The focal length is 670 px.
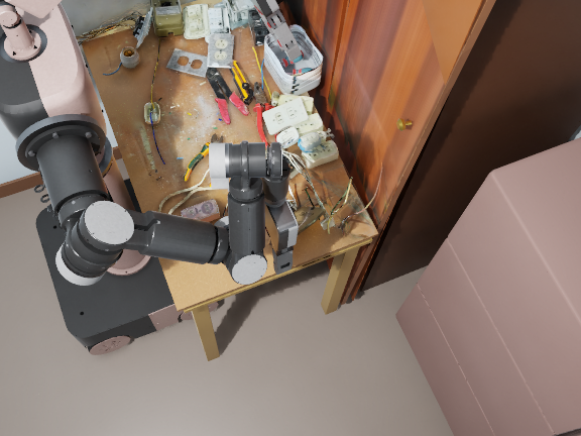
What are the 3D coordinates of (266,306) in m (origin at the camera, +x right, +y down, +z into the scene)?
(-0.085, 0.317, 2.414)

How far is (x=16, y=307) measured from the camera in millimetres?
2373

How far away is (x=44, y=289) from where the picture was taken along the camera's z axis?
2.405 metres

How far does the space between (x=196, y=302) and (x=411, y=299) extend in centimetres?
83.7

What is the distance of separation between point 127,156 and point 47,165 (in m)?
0.553

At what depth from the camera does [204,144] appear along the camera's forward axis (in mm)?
1782

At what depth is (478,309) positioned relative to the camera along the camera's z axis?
5.627ft

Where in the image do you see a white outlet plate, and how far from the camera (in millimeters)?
(298, 113), 1807 millimeters

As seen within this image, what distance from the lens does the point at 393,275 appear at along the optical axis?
2.422 meters

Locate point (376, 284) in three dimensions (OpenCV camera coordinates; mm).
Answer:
(312, 239, 2438)

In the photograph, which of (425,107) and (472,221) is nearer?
(425,107)

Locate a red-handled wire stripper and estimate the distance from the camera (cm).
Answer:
(213, 74), 188.9 cm

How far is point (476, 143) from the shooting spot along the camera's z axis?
1.607m

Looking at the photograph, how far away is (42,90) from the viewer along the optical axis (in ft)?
4.010

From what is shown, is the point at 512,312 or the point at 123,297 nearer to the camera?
the point at 512,312

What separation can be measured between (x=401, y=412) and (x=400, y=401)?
37 millimetres

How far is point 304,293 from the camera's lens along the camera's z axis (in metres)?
2.441

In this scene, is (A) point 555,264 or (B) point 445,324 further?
(B) point 445,324

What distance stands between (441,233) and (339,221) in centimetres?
59.2
